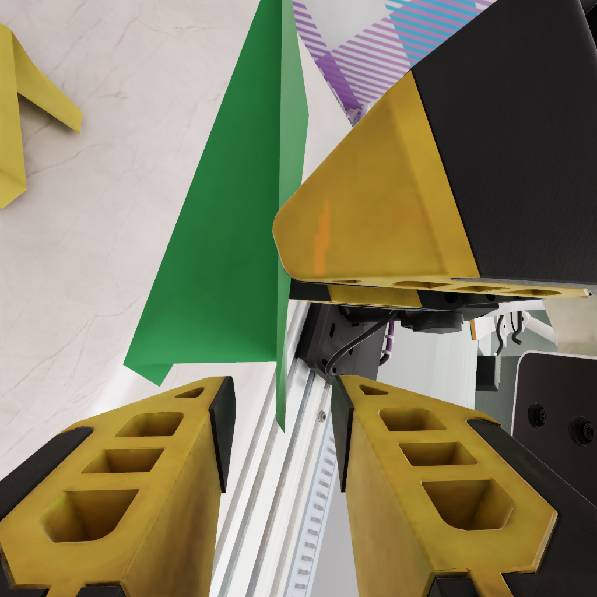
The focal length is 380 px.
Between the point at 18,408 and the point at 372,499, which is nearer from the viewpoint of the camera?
the point at 372,499

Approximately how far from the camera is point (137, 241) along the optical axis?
10.18 inches

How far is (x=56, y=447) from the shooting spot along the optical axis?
65mm

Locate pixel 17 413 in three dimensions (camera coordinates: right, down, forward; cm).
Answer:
(-14.6, 5.9, 19.7)

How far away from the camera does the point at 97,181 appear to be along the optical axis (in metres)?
0.24

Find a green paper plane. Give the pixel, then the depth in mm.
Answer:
(239, 302), 143 mm

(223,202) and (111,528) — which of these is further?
(223,202)

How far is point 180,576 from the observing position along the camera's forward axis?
6.0cm

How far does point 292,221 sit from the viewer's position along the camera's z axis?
0.08 metres

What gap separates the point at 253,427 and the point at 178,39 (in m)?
0.32

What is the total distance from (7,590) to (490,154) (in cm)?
8.4

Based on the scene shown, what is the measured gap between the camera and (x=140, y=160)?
0.27 metres

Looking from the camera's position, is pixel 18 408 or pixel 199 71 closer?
pixel 18 408

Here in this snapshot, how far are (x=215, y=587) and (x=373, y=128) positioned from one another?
1.083 feet

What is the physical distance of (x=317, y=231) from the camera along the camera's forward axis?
0.08 m

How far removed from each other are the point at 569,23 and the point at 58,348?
24.7 centimetres

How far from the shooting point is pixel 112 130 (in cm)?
25.3

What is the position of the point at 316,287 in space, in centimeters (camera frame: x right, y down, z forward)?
(0.8, -0.4, 15.7)
